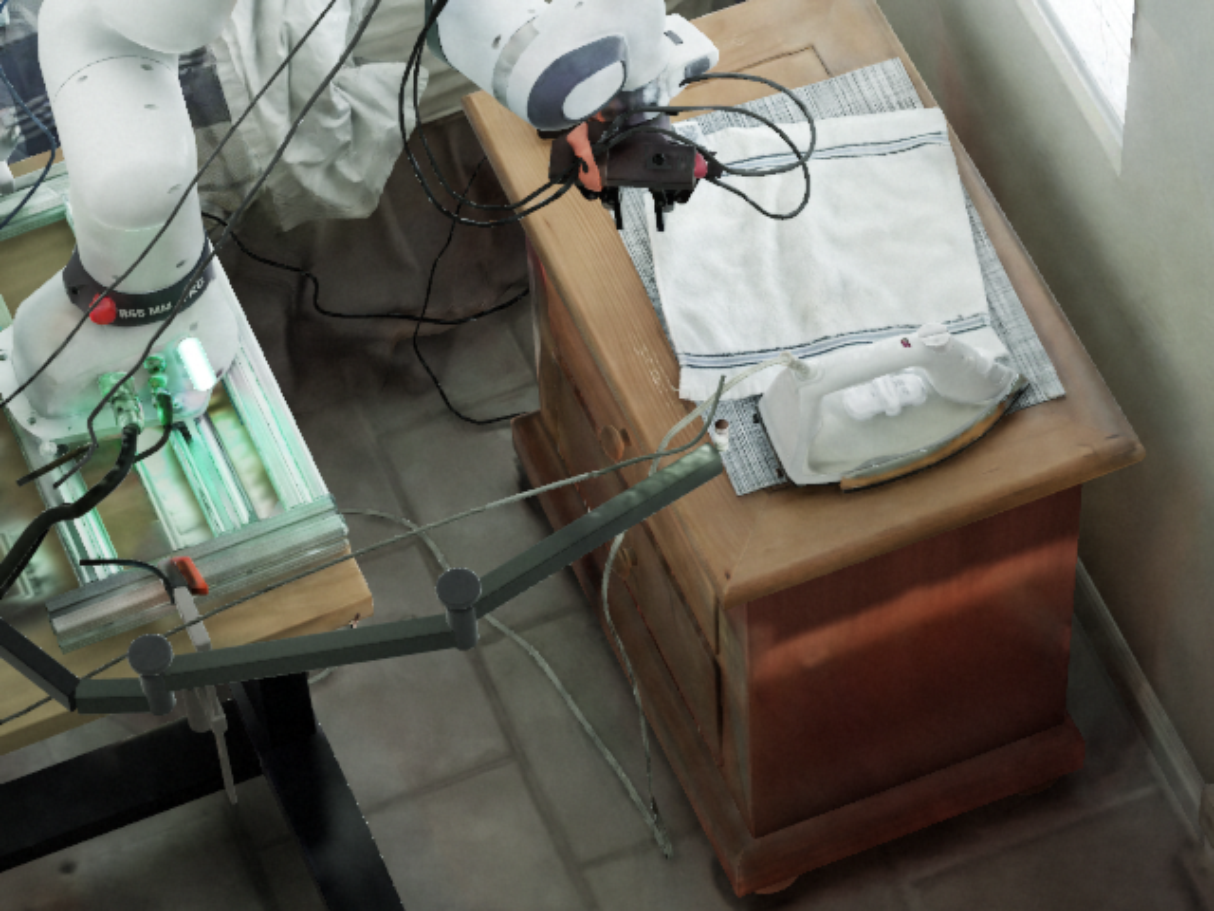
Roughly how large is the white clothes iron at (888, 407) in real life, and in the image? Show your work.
Actual size ≈ 26.0 cm
Edge pixels: (764, 432), (1029, 380)
Apparent size = √((1029 - 764)² + (432 - 380)²) = 270 px
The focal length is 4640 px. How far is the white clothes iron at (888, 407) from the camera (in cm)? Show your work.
Distance = focal length · actual size / apparent size = 4640 · 26.0 / 270 = 446.8 cm
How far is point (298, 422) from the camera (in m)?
5.124
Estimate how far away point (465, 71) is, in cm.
412.5
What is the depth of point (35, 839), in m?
4.680
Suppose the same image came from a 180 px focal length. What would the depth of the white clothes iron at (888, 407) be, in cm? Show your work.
Distance = focal length · actual size / apparent size = 180 · 26.0 / 270 = 17.3 cm
